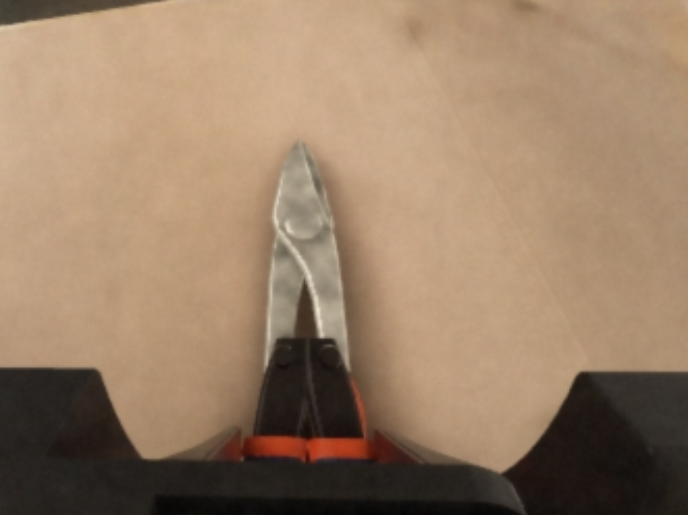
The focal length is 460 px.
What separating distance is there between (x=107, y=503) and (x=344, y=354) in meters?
0.14

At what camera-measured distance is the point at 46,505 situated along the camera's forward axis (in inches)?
1.38

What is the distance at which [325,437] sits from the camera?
154 millimetres

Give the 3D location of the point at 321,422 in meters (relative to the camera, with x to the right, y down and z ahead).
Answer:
(-0.011, 0.050, 0.155)

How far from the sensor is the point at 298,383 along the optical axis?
0.526 feet

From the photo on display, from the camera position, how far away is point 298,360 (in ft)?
0.54

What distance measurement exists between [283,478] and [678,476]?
3.3 centimetres

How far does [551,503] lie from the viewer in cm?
6.4

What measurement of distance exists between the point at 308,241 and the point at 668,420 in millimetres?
146

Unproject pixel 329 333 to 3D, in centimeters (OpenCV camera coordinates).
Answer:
(-0.9, 2.5, 17.2)

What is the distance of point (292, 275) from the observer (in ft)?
0.61

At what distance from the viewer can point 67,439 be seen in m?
0.04

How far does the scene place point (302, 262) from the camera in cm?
18.3

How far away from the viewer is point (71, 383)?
0.05 m

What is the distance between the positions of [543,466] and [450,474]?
28 millimetres

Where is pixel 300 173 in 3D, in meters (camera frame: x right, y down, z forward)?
(-0.023, -0.038, 0.200)
